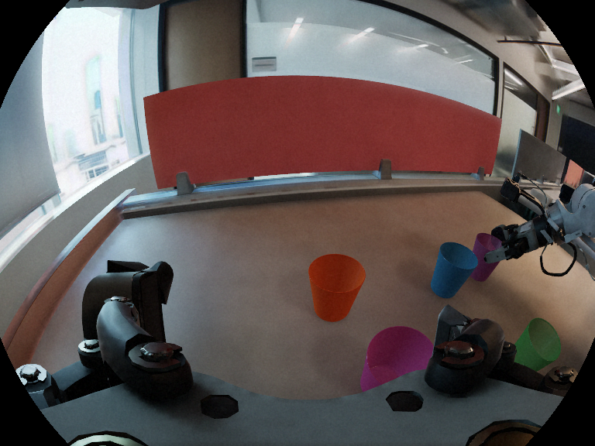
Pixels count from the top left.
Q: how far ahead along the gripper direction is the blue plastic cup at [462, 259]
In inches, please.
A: Approximately 9.0 in.
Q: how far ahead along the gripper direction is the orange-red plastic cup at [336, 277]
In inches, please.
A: Approximately 9.5 in.
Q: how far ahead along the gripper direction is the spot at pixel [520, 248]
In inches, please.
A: Approximately 5.5 in.
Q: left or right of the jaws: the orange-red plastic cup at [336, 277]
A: Hmm, right.
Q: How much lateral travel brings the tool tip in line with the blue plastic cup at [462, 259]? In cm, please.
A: 30.9 cm right or so.
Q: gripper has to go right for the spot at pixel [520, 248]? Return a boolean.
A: true
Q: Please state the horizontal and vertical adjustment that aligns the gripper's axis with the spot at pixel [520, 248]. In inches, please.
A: It's 15.3 in right and 0.8 in up in the gripper's frame.
